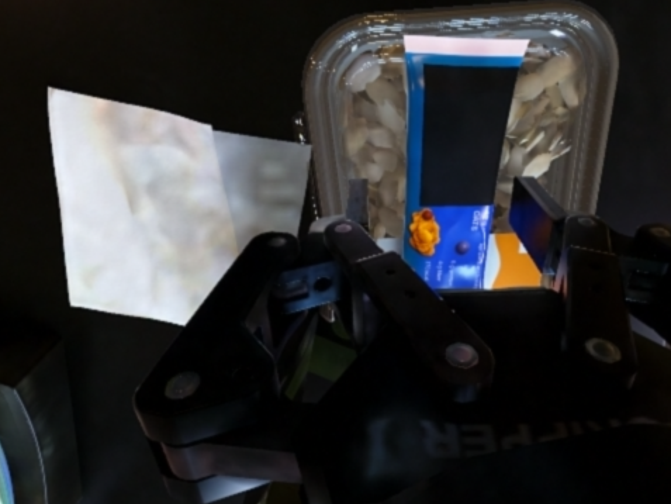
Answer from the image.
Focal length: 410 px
**What's the z-distance of the clear plastic food container at <297, 120> from the camera?**
0.188 meters

**Which sits in front relative to the camera, pixel <48, 483> or the snack bar at <453, 176>?**
the snack bar at <453, 176>

**Along the viewing direction, how far away is pixel <85, 152>?**
0.276 meters

**how much behind pixel <601, 365> is pixel <201, 93>**
0.182 meters

**What distance separates pixel <605, 348> from the camera?**
0.071 meters

**what is distance between pixel <605, 348> and the snack bar at <453, 176>**
0.121 meters

